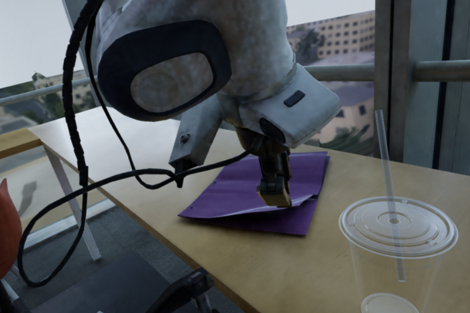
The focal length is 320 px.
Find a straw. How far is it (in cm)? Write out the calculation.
Pixel: (389, 183)
Edge pixels: (378, 109), (394, 223)
Apparent span = √((394 − 378)² + (223 − 109)²) = 115 px
Real span ≈ 11.3 cm
Distance = focal length × real span / apparent span = 320 × 11.3 / 115 = 31.4 cm
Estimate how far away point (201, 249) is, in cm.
52.6
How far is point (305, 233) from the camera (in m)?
0.504
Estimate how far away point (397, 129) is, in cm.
68.1
